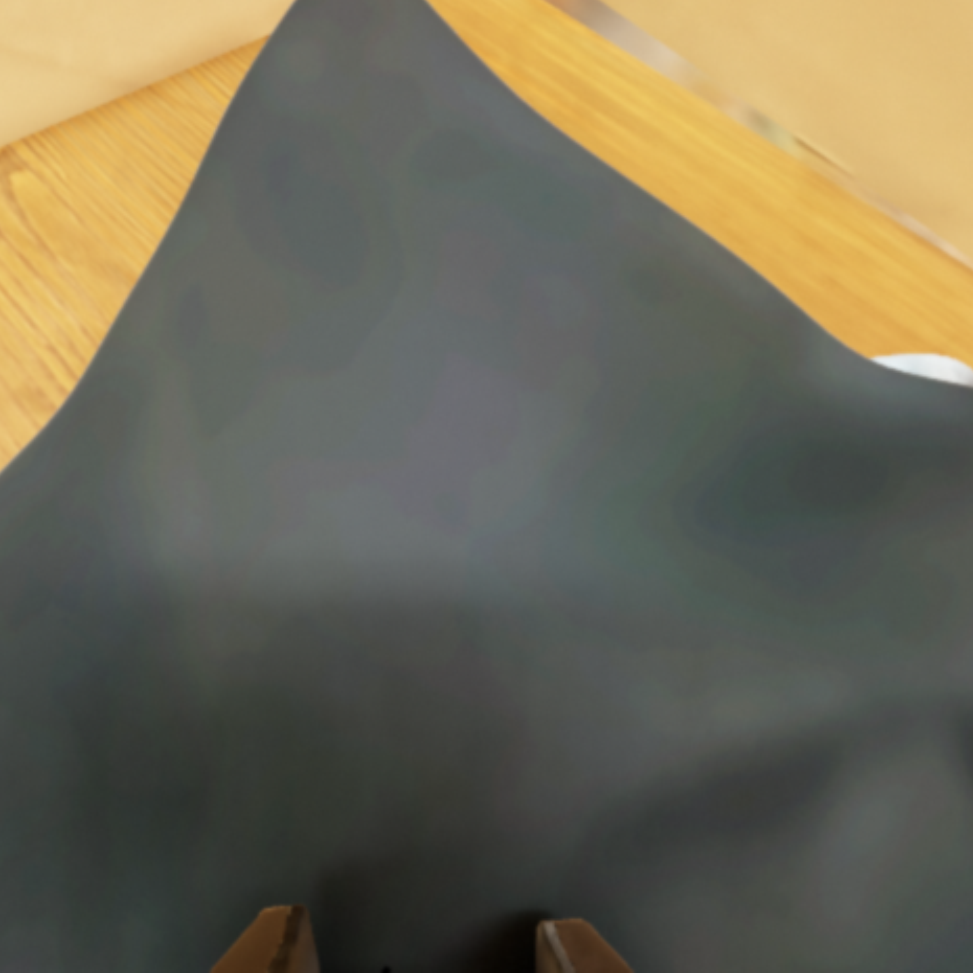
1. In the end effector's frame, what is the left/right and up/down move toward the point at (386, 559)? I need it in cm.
Left 0.4 cm; up 3.4 cm.
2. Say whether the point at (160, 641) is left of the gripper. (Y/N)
Y.
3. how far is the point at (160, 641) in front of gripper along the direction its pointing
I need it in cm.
Approx. 2.9 cm.
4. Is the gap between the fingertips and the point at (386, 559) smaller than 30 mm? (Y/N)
N.
